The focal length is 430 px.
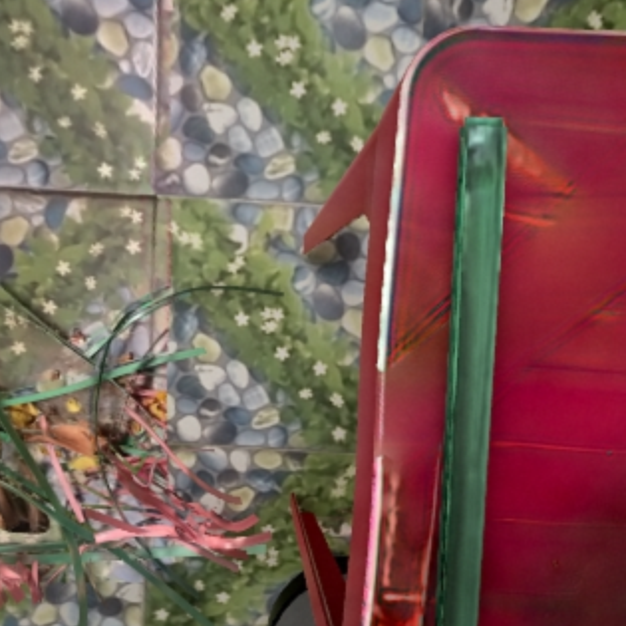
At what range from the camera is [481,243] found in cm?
20.8

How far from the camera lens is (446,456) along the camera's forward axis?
0.694 ft

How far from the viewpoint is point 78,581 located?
0.586 meters

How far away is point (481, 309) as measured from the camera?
8.13 inches

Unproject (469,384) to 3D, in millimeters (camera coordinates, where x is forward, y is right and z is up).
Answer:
(204, 73, -36)

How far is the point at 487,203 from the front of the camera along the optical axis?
209 mm

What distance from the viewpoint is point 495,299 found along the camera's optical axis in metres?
0.207

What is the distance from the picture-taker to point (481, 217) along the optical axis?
0.208 meters

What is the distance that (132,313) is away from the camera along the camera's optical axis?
26.53 inches

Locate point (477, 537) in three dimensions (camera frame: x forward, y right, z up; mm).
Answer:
(201, 81, -112)

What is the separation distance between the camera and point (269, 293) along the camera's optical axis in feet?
2.269

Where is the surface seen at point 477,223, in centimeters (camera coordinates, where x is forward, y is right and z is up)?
(20.8, 7.3, 3.6)
